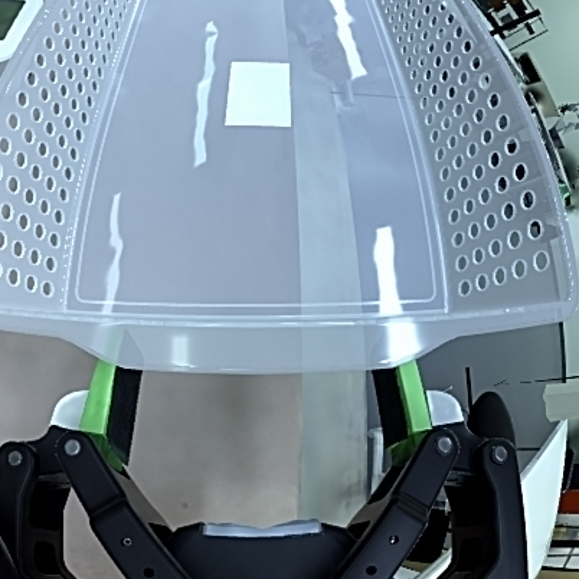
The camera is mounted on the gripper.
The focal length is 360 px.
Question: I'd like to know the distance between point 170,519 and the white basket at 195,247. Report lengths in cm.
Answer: 18.0

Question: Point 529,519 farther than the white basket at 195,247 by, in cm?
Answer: 50.4

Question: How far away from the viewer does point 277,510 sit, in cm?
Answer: 24.6

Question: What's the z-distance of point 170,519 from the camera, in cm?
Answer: 19.6

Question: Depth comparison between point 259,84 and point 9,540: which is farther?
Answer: point 259,84

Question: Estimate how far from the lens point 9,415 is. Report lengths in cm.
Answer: 14.8

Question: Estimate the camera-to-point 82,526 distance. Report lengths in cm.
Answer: 16.0

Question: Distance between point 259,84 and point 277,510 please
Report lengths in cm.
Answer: 29.9

